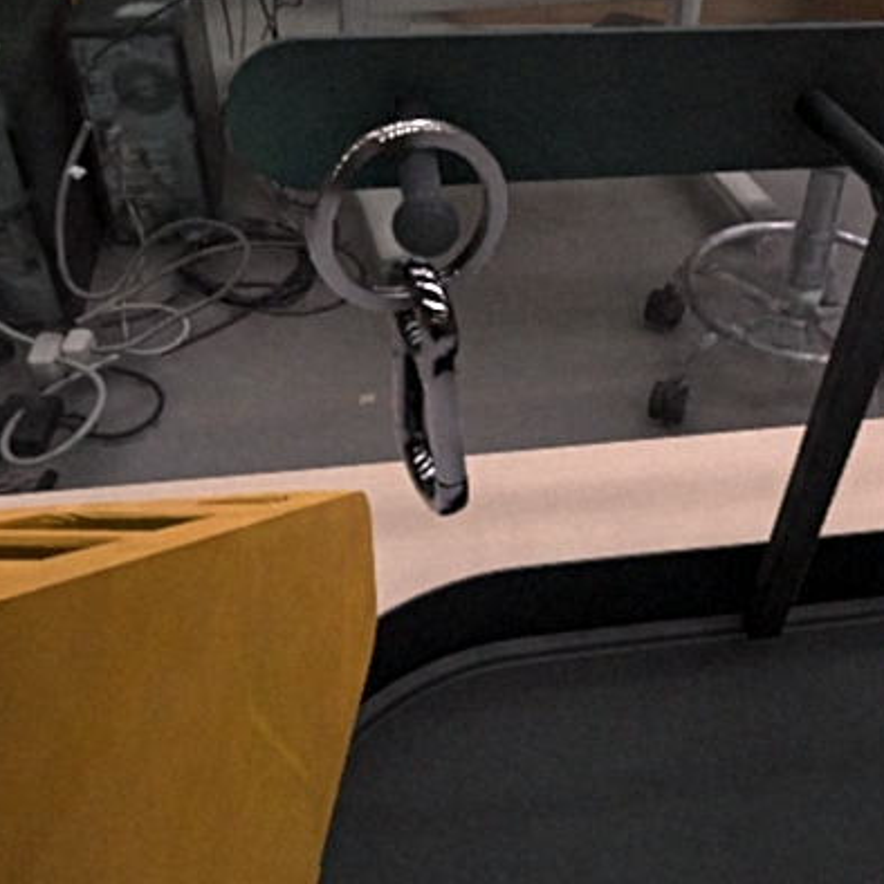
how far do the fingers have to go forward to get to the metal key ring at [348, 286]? 6.1 cm
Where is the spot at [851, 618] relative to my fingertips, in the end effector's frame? 7.5 cm to the right; 13.0 cm down; 18.8 cm forward
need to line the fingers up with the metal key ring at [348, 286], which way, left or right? Left
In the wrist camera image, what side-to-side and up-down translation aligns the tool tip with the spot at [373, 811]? 5.8 cm to the left; 14.3 cm down
